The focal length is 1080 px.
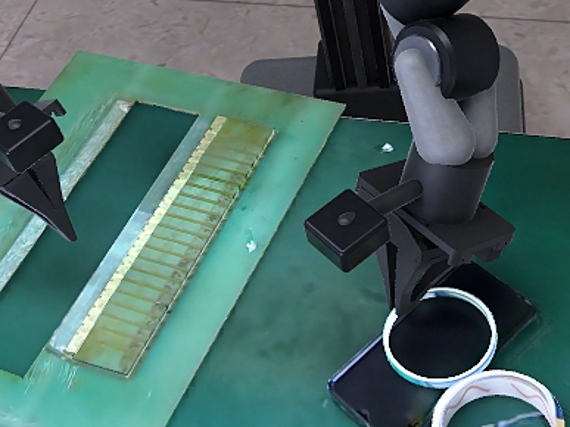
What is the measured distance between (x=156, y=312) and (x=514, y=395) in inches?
11.31

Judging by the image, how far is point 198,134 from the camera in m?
0.992

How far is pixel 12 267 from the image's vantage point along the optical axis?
36.68 inches

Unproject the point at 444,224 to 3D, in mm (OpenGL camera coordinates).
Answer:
(109, -8, -740)

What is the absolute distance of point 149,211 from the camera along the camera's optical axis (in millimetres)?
944

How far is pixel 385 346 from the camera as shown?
31.34 inches

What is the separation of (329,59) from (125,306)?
811 millimetres

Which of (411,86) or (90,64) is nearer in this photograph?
(411,86)

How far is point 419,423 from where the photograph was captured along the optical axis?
764 millimetres

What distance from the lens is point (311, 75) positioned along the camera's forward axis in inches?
71.19

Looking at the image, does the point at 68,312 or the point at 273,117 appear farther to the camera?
the point at 273,117

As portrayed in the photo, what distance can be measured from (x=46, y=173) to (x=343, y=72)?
0.881m

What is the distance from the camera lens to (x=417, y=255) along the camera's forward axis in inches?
29.26

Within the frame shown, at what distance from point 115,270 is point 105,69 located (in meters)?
0.253

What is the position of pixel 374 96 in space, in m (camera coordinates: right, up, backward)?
(0.138, 0.179, -1.655)

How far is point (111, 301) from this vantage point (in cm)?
88.4

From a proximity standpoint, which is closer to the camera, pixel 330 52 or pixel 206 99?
pixel 206 99
